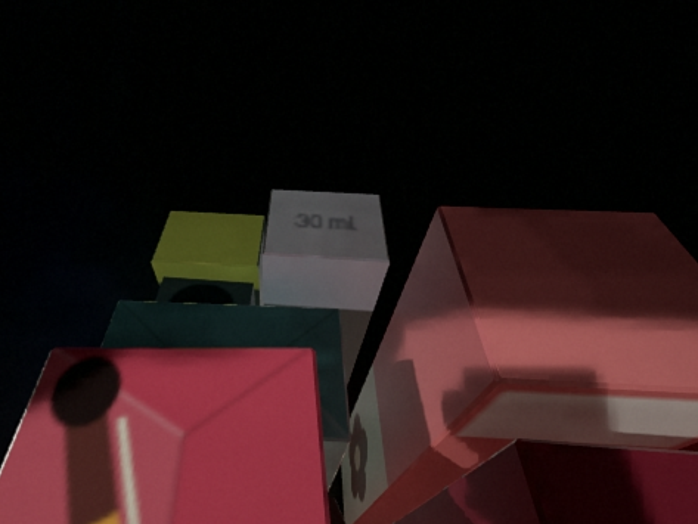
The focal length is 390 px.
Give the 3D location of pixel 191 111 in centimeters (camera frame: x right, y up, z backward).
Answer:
(-11.8, 11.0, -27.2)

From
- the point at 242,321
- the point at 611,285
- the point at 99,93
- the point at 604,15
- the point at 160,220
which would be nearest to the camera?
the point at 611,285

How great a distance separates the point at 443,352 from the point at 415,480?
2.29 inches

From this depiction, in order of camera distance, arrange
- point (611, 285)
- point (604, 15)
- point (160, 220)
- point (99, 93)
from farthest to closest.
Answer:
point (160, 220), point (604, 15), point (99, 93), point (611, 285)

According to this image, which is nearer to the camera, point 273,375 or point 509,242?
point 273,375

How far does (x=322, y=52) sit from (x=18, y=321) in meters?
0.23

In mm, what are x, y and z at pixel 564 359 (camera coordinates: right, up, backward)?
(40, -19, -85)

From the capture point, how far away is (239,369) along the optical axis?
67mm

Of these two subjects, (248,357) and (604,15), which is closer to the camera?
(248,357)

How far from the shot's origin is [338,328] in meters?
0.14

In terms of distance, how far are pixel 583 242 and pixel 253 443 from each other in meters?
0.09

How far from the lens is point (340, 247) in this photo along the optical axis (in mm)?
153

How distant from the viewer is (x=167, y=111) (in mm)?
269

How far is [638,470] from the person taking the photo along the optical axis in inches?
3.06

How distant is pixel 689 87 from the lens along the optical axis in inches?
11.89

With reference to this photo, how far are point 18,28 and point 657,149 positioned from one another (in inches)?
15.52

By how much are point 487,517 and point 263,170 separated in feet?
0.92

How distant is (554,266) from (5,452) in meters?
0.20

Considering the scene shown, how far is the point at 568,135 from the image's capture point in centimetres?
31.9

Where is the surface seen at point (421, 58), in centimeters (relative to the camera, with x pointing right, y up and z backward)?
(4.0, 12.8, -26.6)

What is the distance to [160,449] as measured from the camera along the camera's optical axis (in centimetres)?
5.6

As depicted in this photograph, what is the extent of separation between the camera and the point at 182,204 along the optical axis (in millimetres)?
332
